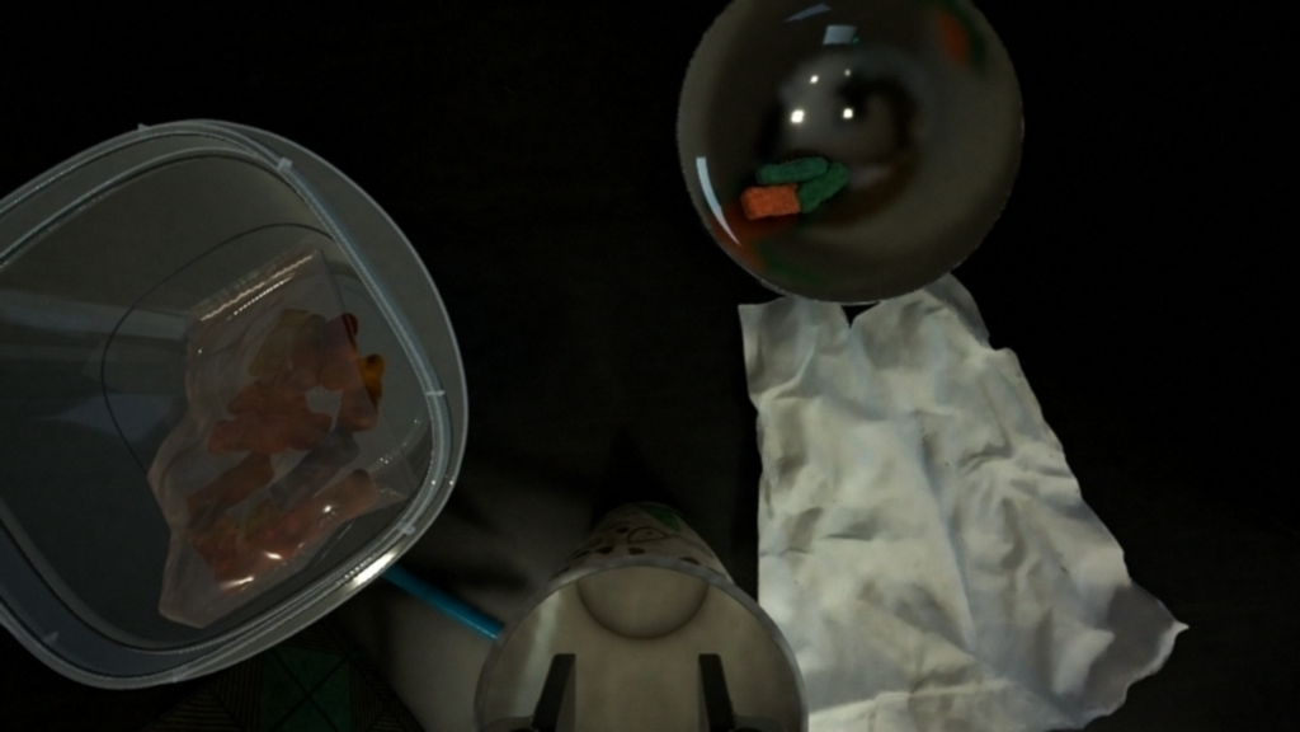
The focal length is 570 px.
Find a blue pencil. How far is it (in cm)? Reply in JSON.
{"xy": [488, 628], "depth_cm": 25.6}
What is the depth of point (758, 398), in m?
0.245
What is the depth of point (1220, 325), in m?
0.246
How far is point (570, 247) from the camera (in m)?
0.259
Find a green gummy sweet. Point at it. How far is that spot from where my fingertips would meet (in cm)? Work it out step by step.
Where the fingertips would meet: at (638, 684), depth ≈ 17.2 cm
Green gummy sweet: at (811, 191), depth ≈ 25.0 cm
Ahead = object depth - fingertip depth = 25.0 - 17.2 = 7.8 cm
Right of the fingertips ≈ 7.5 cm
Down from the fingertips ≈ -17.4 cm
Straight-line distance = sqrt(ahead^2 + right^2 + down^2) = sqrt(7.8^2 + 7.5^2 + (-17.4)^2) = 20.5 cm
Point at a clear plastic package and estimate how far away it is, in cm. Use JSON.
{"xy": [243, 449], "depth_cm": 18.8}
